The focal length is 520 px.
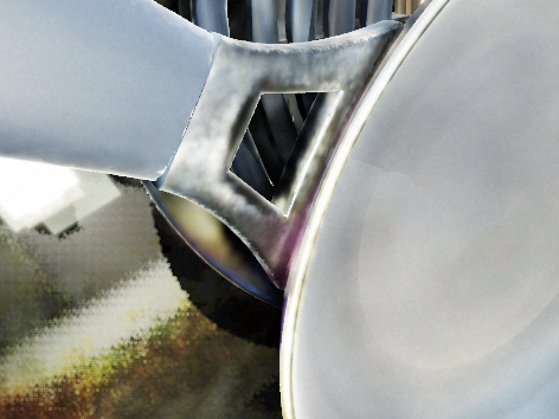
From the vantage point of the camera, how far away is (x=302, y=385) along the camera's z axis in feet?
0.448

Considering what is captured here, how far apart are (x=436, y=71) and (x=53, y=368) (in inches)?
5.17

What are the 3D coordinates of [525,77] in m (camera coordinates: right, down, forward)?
(0.078, -0.042, 0.158)

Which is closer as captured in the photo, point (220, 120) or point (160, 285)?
point (220, 120)

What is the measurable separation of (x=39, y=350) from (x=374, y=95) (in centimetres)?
10.9

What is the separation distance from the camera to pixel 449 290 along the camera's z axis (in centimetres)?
18.0

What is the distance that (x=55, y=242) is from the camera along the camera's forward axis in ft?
0.430

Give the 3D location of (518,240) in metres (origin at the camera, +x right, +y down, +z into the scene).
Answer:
(0.090, 0.012, 0.188)

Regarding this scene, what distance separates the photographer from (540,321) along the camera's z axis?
0.709 feet

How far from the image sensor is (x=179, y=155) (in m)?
0.067

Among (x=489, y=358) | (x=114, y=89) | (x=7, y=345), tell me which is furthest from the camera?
(x=489, y=358)

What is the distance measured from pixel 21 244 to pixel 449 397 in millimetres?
161

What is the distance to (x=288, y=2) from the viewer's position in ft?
0.402

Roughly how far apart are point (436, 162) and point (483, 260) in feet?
0.169

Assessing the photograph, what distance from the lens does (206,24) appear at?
0.373 feet

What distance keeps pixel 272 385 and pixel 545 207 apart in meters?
0.121

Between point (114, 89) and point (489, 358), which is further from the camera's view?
point (489, 358)

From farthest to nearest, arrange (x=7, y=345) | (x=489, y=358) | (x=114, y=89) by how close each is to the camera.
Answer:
(x=489, y=358) > (x=7, y=345) > (x=114, y=89)

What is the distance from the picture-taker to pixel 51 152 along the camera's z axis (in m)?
0.056

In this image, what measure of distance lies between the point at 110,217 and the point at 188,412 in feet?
0.247

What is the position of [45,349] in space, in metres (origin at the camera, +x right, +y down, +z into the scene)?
(-0.061, 0.037, 0.141)

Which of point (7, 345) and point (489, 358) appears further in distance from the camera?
point (489, 358)

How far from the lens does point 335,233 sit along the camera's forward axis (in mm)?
143
